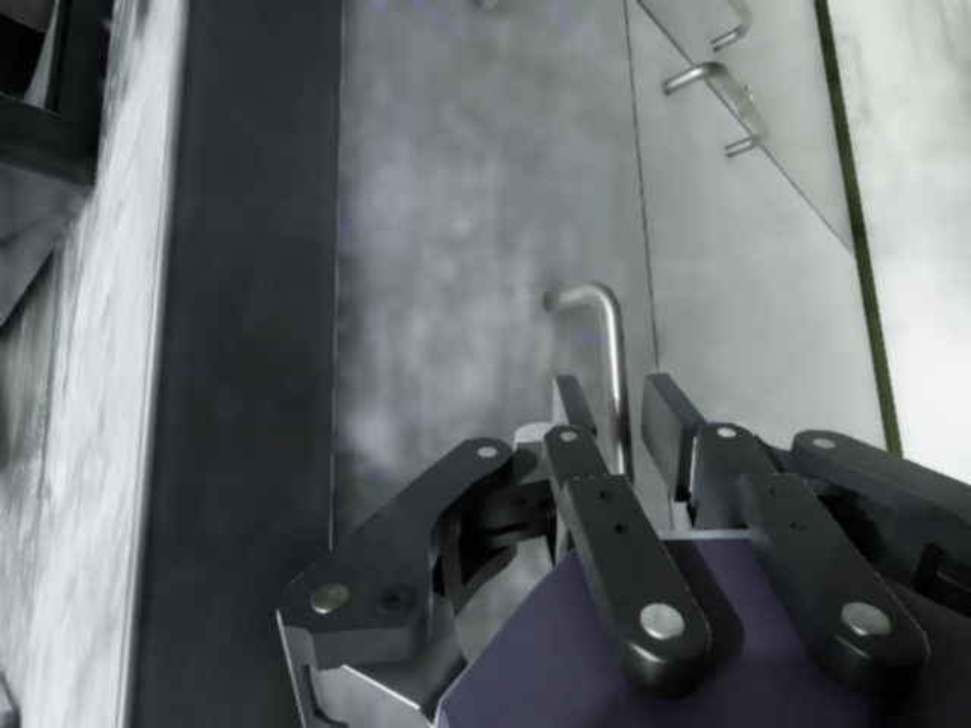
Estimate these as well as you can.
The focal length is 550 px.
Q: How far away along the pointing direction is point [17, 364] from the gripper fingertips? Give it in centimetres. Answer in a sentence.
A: The forward distance from the fingertips along the tool axis to point [17, 364] is 5.5 centimetres.
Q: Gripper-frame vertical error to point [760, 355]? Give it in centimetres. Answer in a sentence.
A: The up/down offset of point [760, 355] from the tool axis, in gripper coordinates, is 5.3 centimetres down.
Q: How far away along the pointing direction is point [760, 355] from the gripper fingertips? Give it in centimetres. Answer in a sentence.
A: The forward distance from the fingertips along the tool axis to point [760, 355] is 19.3 centimetres.
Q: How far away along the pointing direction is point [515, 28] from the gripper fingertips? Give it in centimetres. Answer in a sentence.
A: The forward distance from the fingertips along the tool axis to point [515, 28] is 8.8 centimetres.
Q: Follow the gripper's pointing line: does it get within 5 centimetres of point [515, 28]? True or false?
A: false
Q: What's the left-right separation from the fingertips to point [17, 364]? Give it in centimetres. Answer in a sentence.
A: The TCP must translate sideways to align with point [17, 364], by 23.4 centimetres to the left.
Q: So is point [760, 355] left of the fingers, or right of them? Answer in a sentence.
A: For alignment with point [760, 355], the direction of travel is right.
